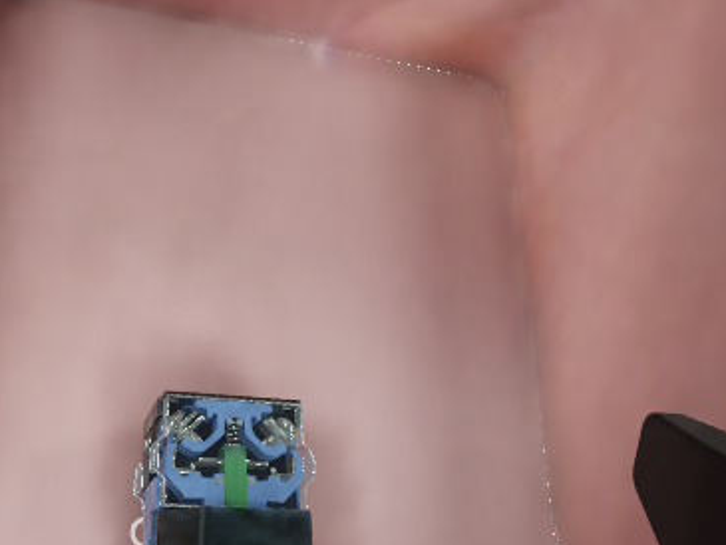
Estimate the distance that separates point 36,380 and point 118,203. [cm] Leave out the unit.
5.2
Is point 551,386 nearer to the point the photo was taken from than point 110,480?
No.
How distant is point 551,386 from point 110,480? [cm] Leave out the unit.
12.4
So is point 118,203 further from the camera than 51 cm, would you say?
No.
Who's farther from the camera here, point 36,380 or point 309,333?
point 309,333
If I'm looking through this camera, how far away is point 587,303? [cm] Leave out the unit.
23.8
